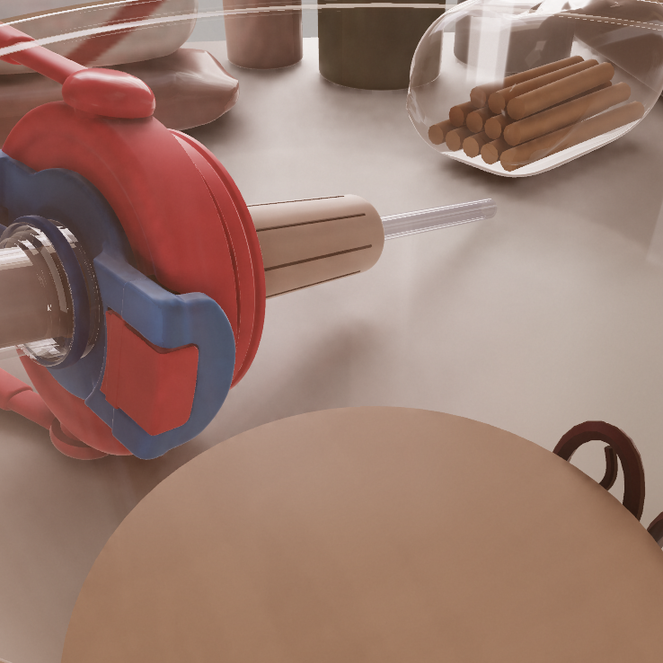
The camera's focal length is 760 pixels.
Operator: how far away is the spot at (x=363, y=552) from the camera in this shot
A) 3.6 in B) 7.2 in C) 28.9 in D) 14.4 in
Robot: A) 3.6 in
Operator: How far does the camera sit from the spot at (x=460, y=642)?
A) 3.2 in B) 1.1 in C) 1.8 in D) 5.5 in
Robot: A) 3.2 in
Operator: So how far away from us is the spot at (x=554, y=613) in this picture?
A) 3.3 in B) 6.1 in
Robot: A) 3.3 in
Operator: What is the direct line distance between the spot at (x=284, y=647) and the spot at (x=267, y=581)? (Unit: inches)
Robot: 0.3 in
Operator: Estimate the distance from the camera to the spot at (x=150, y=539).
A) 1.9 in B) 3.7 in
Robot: B) 3.7 in
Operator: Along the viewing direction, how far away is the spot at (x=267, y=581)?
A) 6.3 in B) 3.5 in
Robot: B) 3.5 in
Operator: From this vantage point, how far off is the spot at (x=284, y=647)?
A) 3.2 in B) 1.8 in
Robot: A) 3.2 in
